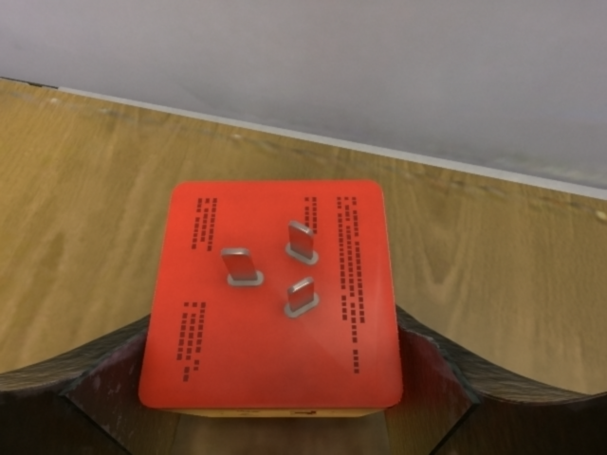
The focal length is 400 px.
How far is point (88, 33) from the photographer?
0.693ft

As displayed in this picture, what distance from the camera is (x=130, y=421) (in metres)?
0.09

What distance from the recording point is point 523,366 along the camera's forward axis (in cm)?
15.6

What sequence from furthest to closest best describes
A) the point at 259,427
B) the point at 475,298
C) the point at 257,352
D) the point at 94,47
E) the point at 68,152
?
the point at 94,47
the point at 68,152
the point at 475,298
the point at 259,427
the point at 257,352

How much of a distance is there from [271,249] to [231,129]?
4.61 inches

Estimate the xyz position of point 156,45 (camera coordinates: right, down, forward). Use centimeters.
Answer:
(-7.6, -9.5, 20.9)

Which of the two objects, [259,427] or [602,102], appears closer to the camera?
[259,427]

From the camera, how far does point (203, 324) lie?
0.10 m

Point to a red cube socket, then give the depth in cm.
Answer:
(256, 327), 9.7 cm

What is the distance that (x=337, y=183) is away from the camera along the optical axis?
115mm

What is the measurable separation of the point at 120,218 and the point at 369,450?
140mm

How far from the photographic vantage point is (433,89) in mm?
198

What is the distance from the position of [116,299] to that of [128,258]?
18 mm

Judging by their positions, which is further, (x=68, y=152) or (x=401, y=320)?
(x=68, y=152)

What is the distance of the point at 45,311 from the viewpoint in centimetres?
16.2

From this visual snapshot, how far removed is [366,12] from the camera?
0.557ft

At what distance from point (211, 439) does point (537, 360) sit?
0.415 ft

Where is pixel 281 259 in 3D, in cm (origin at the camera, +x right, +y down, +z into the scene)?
(-0.6, 0.8, 10.5)
